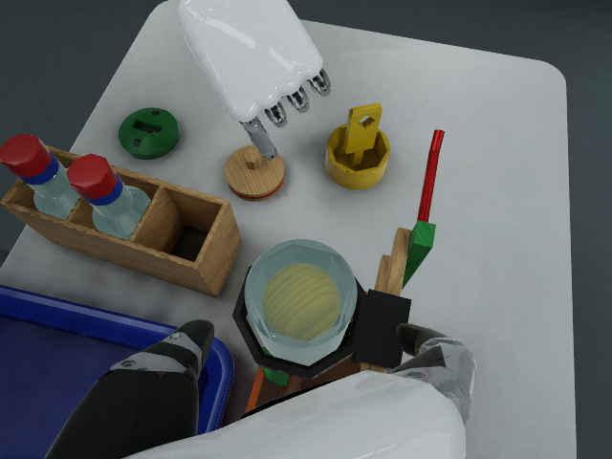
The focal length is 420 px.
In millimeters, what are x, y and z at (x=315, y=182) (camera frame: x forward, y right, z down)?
(459, 10, -51)

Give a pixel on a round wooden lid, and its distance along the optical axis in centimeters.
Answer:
(256,175), 43.5 centimeters

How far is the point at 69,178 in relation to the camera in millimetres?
304

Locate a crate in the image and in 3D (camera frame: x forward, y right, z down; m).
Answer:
(199, 226), at (0.417, -0.105, -0.003)

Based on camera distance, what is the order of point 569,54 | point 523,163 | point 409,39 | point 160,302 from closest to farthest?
point 160,302, point 523,163, point 409,39, point 569,54

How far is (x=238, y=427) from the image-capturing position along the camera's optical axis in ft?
0.251

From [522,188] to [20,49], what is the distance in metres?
1.776

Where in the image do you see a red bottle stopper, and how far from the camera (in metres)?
(25, 163), 0.311 metres

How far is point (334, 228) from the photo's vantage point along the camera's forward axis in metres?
0.436

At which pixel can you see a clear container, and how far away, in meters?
(297, 295), 0.183 meters

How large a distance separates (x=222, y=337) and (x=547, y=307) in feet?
1.011

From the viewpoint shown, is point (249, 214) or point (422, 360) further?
point (249, 214)

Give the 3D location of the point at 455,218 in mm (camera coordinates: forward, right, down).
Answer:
(441, 156, -12)

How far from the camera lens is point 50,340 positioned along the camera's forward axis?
38.4 cm

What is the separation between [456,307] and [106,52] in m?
1.595

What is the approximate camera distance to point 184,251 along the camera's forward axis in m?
0.416

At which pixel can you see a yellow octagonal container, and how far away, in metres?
(367, 146), 0.436 metres

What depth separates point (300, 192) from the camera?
453mm

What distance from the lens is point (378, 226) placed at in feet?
1.434

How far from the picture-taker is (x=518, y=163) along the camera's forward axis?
1.546 feet

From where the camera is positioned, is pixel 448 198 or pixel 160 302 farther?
pixel 448 198

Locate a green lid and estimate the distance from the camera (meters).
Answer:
(147,120), 0.472 meters

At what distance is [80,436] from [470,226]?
0.412 meters
